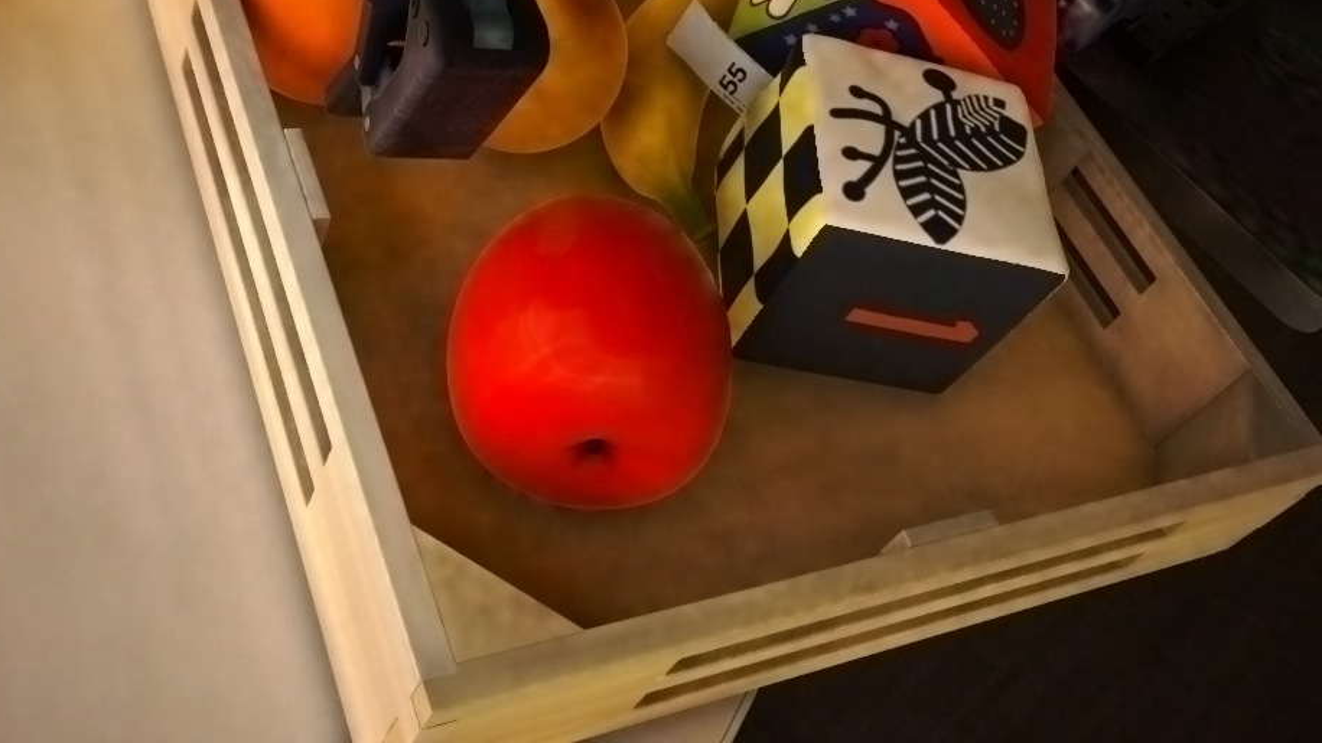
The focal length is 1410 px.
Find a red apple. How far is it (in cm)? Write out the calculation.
Pixel: (644, 349)
Endpoints: (589, 194), (589, 508)
Size in pixels = 508 - 194 = 314 px
Physical size ≈ 8.0 cm
Depth = focal length * physical size / size in pixels = 1410 * 8.0 / 314 = 35.9 cm
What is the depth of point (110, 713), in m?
0.316
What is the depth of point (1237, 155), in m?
0.693
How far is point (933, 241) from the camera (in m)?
0.388
